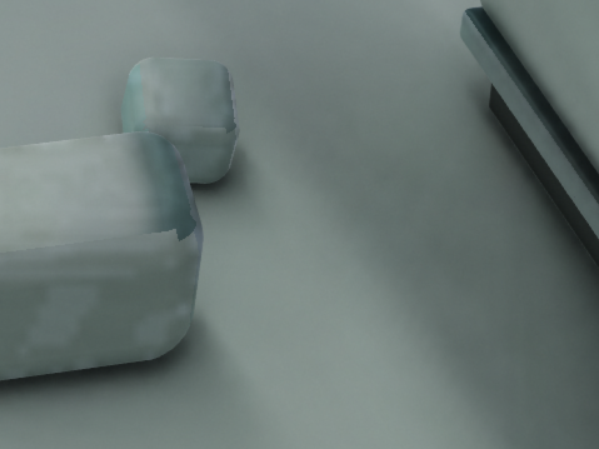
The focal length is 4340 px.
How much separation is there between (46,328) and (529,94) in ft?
0.56

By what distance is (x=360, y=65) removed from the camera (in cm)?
124.5

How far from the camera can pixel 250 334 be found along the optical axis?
1153 mm

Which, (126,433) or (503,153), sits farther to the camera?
(503,153)

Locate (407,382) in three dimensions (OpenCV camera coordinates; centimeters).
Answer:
(2.8, 4.2, 114.8)

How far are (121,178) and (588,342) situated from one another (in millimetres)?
144

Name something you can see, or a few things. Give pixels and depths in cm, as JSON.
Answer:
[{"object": "white case", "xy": [90, 223], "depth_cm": 109.7}]

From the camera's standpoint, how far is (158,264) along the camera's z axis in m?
1.10

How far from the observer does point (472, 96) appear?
4.074 feet

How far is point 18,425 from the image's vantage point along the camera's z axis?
1114 millimetres

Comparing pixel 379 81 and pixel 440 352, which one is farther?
pixel 379 81

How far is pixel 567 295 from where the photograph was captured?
118.4cm

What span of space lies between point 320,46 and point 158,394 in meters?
0.16

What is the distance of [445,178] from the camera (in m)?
1.21

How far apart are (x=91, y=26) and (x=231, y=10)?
43 mm

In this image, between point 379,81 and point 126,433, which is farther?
point 379,81

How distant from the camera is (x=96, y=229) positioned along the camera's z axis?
109.7cm

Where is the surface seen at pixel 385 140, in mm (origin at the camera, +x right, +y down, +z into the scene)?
(24, -24, 1222)
